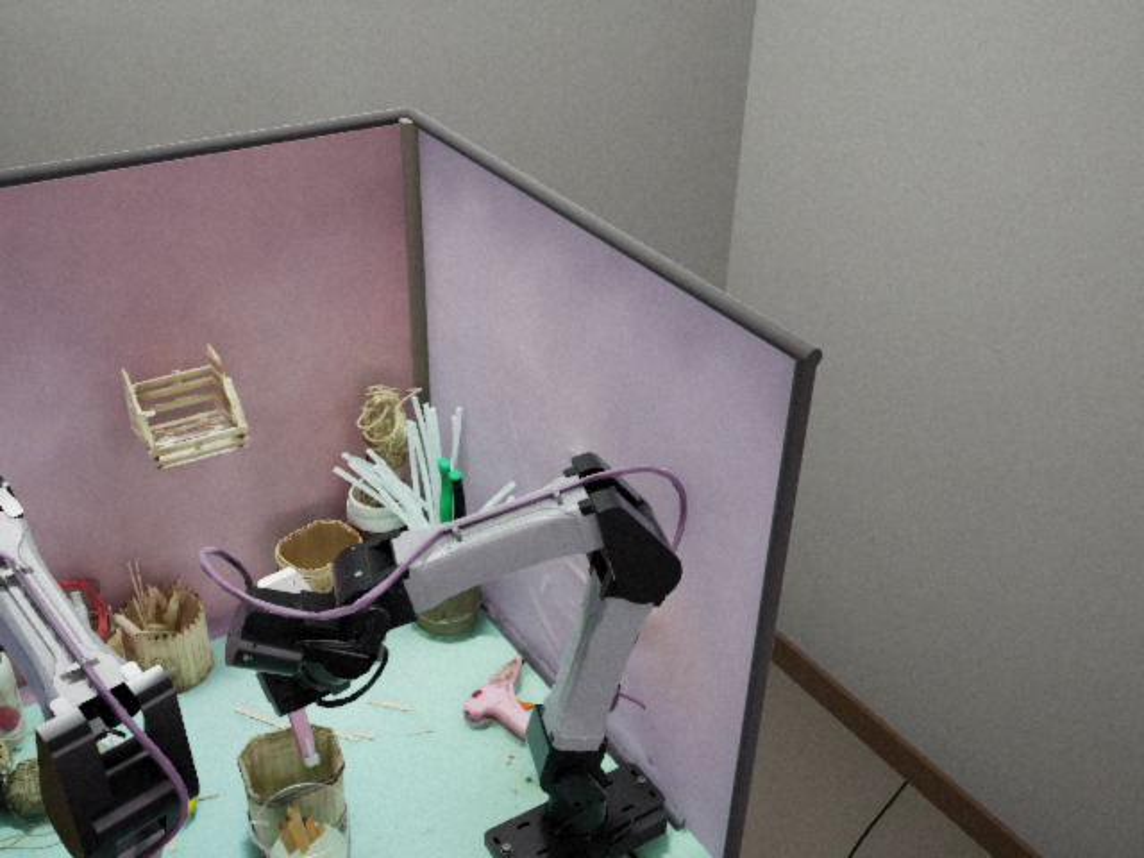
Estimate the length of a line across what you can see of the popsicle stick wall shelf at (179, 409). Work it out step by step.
True span ≈ 12.7 cm
Edges: (130, 423), (235, 394)
Span in the image = sqrt((235 - 130)^2 + (423 - 394)^2) = 109 px
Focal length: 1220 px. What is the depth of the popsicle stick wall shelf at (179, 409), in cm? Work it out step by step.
Depth = focal length * true span / span in the image = 1220 * 12.7 / 109 = 142.1 cm
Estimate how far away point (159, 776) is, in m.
0.881
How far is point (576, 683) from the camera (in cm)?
119.7
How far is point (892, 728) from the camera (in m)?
2.437
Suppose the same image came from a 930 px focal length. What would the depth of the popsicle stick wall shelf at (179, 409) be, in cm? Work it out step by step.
Depth = focal length * true span / span in the image = 930 * 12.7 / 109 = 108.4 cm
